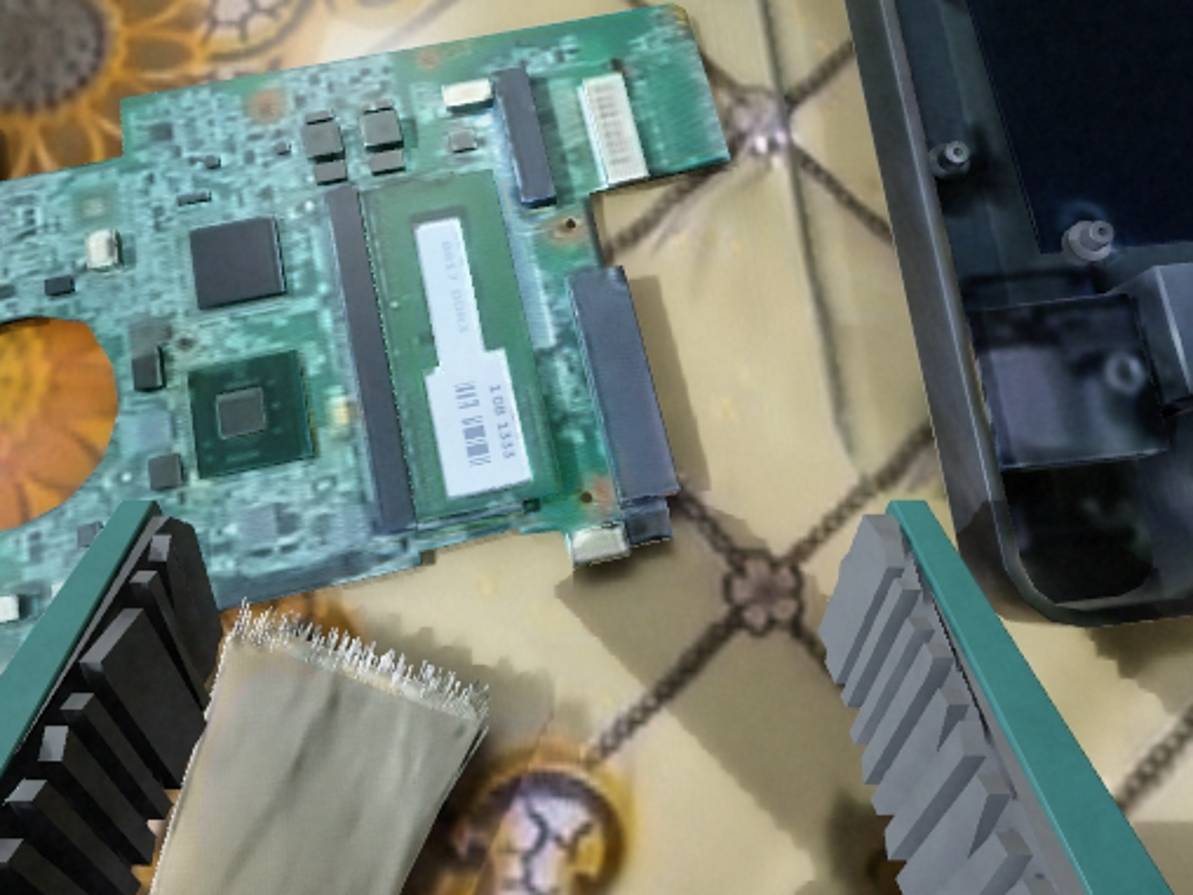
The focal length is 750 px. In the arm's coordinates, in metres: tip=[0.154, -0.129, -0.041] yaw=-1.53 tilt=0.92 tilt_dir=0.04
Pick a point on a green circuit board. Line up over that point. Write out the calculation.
Green circuit board: at (311, 377)
Going straight down, the gripper lands at: (531, 584)
Error right in the picture ≈ -0.044 m
Error up in the picture ≈ 0.041 m
Picture right, in the arm's axes = (cos(yaw), sin(yaw)) = (cos(-1.53), sin(-1.53)) = (0.041, -0.999)
Picture up, in the arm's axes = (-sin(yaw), cos(yaw)) = (0.999, 0.041)
Move = error right × picture right + error up × picture up = -0.044 × (0.041, -0.999) + 0.041 × (0.999, 0.041) = (0.039, 0.046) m
New position = tip + move = (0.154, -0.129) + (0.039, 0.046) = (0.193, -0.083) m
Distance to move = √(0.039² + 0.046²) = 0.060 m
Lined up already (within 0.02 m)? 0.060 ≥ 0.02, so no
